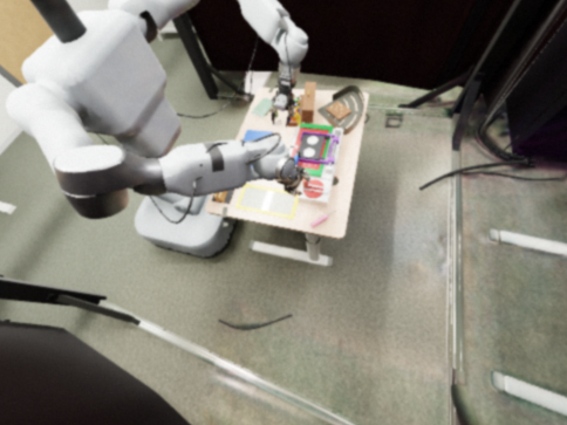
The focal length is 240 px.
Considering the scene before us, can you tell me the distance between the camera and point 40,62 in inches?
22.05

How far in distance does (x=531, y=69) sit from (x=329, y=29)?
130.1 cm

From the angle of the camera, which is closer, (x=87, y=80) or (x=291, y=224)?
(x=87, y=80)

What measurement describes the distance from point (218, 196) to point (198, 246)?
1.508 feet

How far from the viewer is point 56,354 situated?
1.030 m

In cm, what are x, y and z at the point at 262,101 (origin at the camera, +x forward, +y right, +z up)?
(127.1, -11.4, 59.3)

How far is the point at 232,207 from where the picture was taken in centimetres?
101.8

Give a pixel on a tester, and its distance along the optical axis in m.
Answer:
[311, 193], 0.938 m

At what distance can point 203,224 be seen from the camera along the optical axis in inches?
53.46

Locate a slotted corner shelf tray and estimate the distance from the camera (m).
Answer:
(348, 91), 1.224 m

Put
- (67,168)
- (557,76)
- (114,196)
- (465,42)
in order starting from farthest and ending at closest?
(465,42) > (557,76) > (114,196) > (67,168)

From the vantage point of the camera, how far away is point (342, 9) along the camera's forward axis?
5.019 feet

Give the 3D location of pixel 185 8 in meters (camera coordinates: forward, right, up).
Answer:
(0.780, -0.326, 0.673)

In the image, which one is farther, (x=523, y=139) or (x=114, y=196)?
(x=523, y=139)

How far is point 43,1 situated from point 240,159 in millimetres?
560

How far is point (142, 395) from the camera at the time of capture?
3.506 feet

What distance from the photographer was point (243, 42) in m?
1.918

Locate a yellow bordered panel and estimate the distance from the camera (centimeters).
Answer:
[268, 200], 100.5 centimeters

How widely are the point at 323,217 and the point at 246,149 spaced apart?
0.492m

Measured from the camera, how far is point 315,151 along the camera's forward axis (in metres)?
0.992
